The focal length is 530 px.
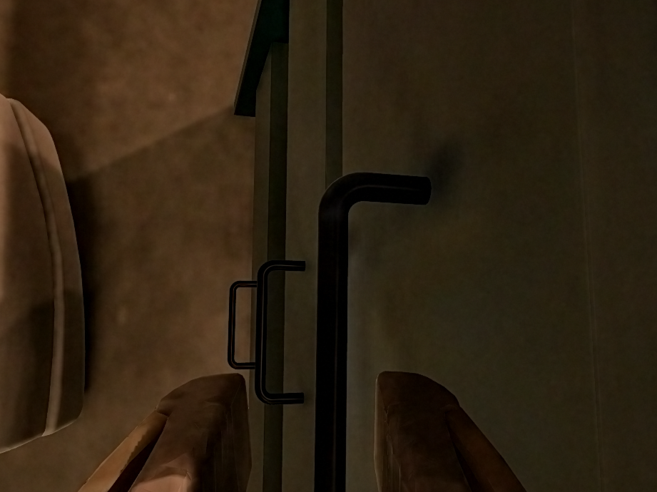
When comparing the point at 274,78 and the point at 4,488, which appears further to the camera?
the point at 4,488

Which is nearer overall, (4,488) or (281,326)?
(281,326)

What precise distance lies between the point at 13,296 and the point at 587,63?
52.6 centimetres

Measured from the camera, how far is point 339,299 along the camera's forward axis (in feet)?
0.410

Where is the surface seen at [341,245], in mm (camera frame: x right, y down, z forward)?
(3, 0, 127)

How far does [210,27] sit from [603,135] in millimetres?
821

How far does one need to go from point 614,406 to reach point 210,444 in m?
0.062

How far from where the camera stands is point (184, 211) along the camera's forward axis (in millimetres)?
767

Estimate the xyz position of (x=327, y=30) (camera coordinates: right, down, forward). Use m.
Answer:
(0.000, -0.135, 0.333)

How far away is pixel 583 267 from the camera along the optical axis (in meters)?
0.081

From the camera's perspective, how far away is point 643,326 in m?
0.082

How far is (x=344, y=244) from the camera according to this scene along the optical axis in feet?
0.418

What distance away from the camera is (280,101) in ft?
1.864

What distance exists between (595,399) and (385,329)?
0.086 metres

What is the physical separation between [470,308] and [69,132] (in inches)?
29.74

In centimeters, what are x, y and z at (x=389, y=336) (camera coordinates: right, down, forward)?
(1.8, 2.7, 15.9)

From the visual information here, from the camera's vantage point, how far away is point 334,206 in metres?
0.127

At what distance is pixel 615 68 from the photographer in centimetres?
8.6

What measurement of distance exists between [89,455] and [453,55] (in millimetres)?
738

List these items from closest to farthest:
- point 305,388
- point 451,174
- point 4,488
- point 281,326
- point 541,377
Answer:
point 541,377 < point 451,174 < point 305,388 < point 281,326 < point 4,488

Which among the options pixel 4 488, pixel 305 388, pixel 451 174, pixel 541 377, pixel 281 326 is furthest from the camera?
pixel 4 488

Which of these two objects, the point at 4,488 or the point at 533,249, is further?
the point at 4,488

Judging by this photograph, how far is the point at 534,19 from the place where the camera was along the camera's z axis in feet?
0.313
